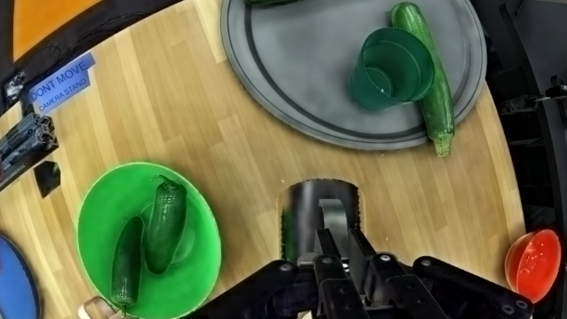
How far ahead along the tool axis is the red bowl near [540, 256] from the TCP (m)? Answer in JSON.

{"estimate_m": 0.130}

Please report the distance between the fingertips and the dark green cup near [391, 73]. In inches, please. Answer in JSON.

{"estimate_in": 9.4}

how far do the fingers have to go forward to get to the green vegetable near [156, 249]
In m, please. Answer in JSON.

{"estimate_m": 0.094}

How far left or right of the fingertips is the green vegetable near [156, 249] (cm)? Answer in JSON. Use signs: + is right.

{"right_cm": -15.8}

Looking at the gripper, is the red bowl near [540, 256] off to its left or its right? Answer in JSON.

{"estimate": "right"}

